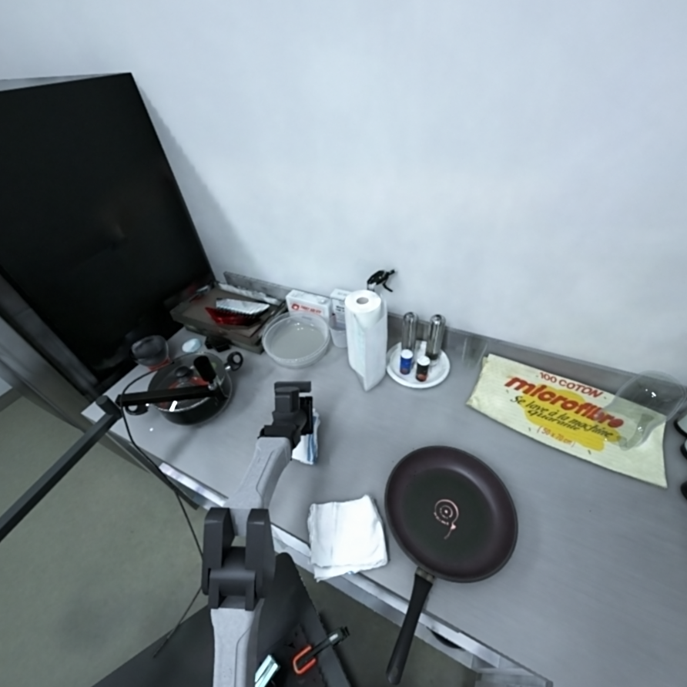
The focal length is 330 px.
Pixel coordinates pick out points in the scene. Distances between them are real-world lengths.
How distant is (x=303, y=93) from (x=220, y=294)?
0.886 m

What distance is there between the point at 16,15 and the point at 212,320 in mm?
1208

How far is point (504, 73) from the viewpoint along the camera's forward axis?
679 mm

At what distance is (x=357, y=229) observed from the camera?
1.086m

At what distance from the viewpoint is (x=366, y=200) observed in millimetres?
1003

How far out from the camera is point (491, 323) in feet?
3.587

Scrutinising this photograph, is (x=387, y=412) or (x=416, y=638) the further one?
(x=416, y=638)

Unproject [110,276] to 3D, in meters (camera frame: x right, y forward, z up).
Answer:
(-0.843, 1.181, 0.242)

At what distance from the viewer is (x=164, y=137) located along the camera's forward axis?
119.5cm

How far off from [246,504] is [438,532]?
0.536 m

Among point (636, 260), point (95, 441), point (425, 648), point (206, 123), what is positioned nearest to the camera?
point (95, 441)

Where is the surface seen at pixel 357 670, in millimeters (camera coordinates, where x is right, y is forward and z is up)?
(57, 1296, -1308)

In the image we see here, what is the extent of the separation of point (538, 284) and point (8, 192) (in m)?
1.495

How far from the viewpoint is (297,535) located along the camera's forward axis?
82.3cm

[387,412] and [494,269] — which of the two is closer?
[494,269]

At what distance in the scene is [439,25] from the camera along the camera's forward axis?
2.216 feet

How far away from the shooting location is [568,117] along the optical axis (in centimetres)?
67.9
